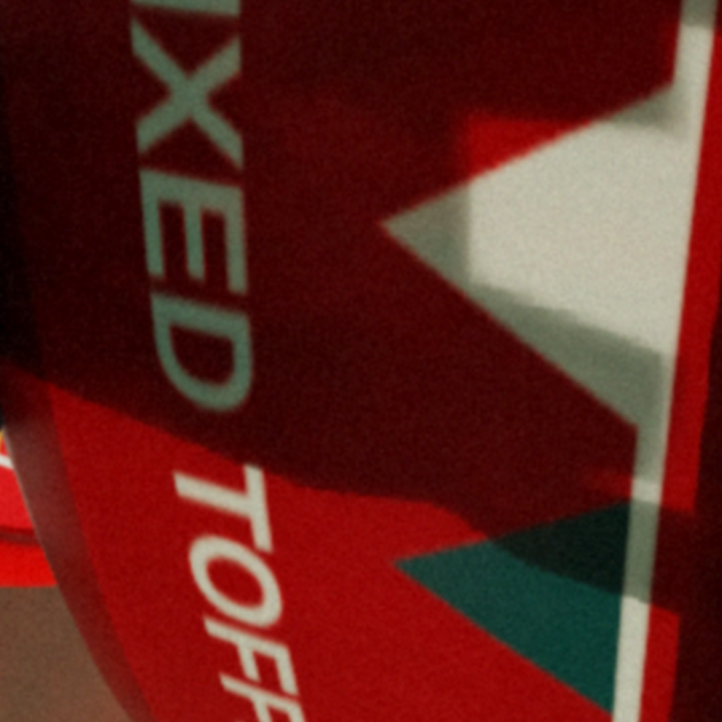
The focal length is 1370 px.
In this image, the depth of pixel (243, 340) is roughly 6.9 cm.
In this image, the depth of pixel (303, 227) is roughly 6.4 cm.
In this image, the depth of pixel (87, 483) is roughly 8.1 cm.
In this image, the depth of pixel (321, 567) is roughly 7.6 cm.
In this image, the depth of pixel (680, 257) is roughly 5.7 cm.
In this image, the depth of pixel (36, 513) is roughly 8.7 cm.
